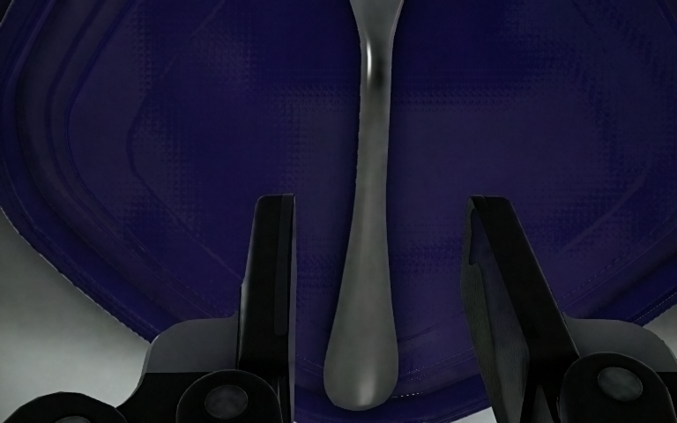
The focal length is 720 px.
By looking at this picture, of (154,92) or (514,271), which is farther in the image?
(154,92)

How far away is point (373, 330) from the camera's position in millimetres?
189

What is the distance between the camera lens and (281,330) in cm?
9.0

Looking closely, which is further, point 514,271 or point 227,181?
point 227,181

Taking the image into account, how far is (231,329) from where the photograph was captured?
94mm

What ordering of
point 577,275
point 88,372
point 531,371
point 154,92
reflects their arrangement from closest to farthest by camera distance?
point 531,371 → point 154,92 → point 577,275 → point 88,372

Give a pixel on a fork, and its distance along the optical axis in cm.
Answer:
[369,376], 20.1 cm

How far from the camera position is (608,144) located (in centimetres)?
16.5

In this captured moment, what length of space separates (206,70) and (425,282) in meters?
0.079

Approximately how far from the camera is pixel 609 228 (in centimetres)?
17.9

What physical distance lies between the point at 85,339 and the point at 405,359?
9.3 cm

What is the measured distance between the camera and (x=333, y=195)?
17.3 centimetres

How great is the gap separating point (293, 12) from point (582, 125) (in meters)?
0.070

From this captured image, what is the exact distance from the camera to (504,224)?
0.361ft

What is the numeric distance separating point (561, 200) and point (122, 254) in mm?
112

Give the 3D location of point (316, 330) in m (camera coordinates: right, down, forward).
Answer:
(-0.006, 0.033, 0.199)

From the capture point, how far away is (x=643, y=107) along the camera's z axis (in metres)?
0.160

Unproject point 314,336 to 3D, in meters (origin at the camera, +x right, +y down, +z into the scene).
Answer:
(-0.007, 0.035, 0.200)
